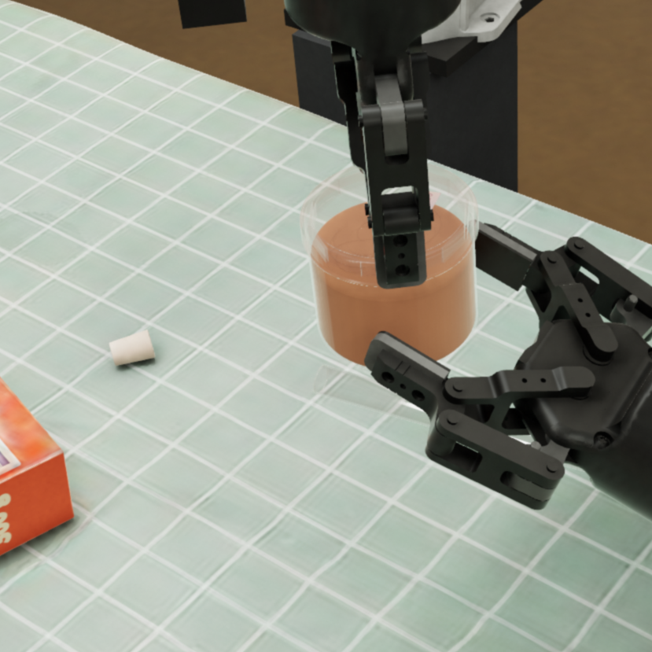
Between the small cork at pixel column 139, row 340 and pixel column 79, row 38, the more distant from the lens is pixel column 79, row 38.
In this image, the depth of pixel column 222, row 417 is roughly 102.3 centimeters.
Given pixel column 614, row 632 and pixel column 321, row 165, the farther one from the lens is pixel column 321, row 165.
In this image, the depth of pixel column 204, row 513 is roughly 95.9 centimeters.
Pixel column 173, row 77 lies at roughly 134.5 centimeters from the camera.
